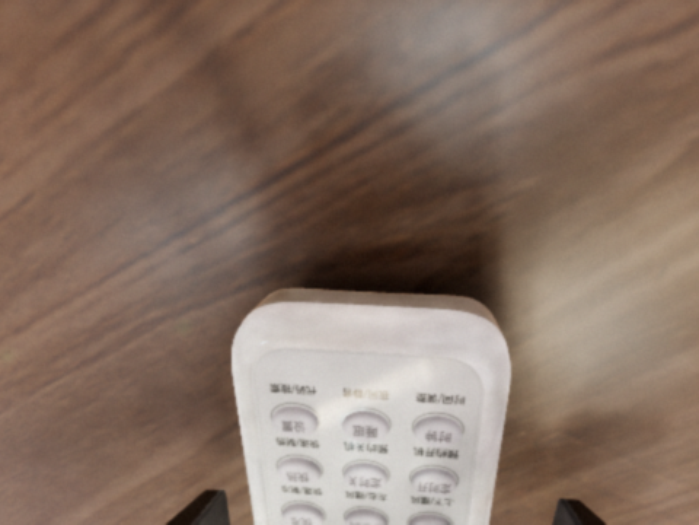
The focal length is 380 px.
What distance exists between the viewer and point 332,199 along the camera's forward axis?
78 millimetres

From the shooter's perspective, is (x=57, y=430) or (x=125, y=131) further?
(x=57, y=430)

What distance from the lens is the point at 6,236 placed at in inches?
3.71

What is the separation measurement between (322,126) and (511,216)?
0.041 metres

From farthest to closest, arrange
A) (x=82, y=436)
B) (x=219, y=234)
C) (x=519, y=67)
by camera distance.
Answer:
1. (x=82, y=436)
2. (x=219, y=234)
3. (x=519, y=67)

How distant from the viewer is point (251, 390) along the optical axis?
0.224ft

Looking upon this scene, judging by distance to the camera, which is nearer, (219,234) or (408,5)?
(408,5)

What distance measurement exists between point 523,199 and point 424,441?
0.048 meters

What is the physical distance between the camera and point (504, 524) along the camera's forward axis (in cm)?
10.1

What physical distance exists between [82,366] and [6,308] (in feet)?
0.071

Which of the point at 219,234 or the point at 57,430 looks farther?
the point at 57,430

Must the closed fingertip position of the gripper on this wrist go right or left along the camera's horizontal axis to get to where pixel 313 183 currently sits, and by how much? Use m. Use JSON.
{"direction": "left", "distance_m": 0.017}

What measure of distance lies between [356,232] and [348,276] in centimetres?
1.0

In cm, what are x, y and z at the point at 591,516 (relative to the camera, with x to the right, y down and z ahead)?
(5.1, 5.3, 7.4)

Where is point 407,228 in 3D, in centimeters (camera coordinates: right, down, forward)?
(1.2, -0.7, 7.7)

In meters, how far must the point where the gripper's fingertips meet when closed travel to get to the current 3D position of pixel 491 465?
0.035

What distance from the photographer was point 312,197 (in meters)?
0.079

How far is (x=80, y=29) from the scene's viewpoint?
0.248 ft

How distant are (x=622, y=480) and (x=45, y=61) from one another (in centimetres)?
15.7

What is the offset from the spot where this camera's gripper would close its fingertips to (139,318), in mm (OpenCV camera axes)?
(-59, -46, 9)

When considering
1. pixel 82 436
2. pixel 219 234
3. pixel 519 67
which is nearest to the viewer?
pixel 519 67

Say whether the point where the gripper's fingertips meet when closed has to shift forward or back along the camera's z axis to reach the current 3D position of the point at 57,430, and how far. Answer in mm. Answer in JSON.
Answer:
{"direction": "forward", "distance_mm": 27}

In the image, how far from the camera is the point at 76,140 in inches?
3.28

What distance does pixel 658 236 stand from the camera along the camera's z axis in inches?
2.71

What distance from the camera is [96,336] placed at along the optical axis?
0.328 feet

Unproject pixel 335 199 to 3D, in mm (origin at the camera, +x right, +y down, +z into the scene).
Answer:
(-2, -13, 78)

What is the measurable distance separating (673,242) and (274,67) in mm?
83
